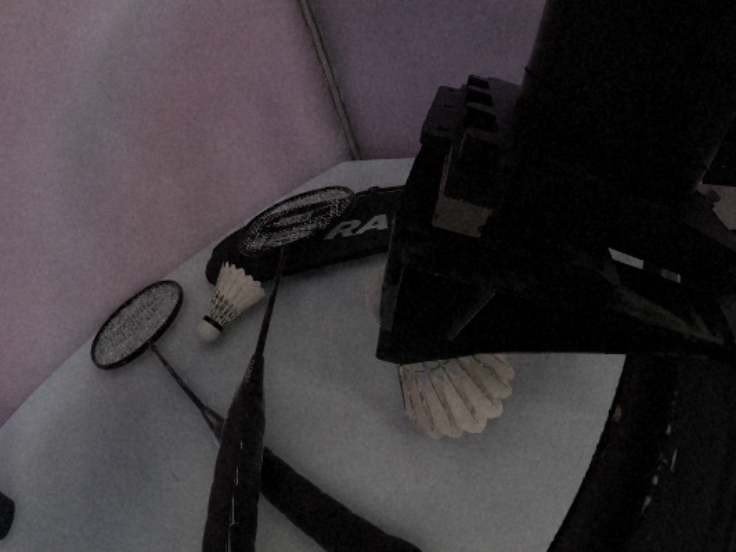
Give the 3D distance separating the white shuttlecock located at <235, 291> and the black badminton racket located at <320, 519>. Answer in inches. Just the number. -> 10.6
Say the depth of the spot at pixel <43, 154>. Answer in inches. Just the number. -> 15.2
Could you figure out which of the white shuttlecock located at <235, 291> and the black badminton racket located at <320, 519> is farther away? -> white shuttlecock
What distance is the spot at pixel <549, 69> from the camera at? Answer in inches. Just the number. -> 2.3
